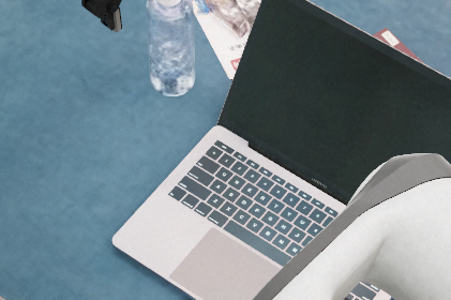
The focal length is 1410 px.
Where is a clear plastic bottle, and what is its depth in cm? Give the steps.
Pixel: (174, 74)
Opposite edges: (148, 44), (194, 42)
Size in pixels = √((194 − 148)² + (44 − 42)²) = 46 px
Real size ≈ 5.7 cm
Distance = focal length × real size ÷ size in pixels = 1410 × 5.7 ÷ 46 = 174.7 cm
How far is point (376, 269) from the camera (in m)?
0.97
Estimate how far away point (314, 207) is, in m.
1.68
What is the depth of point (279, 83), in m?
1.69
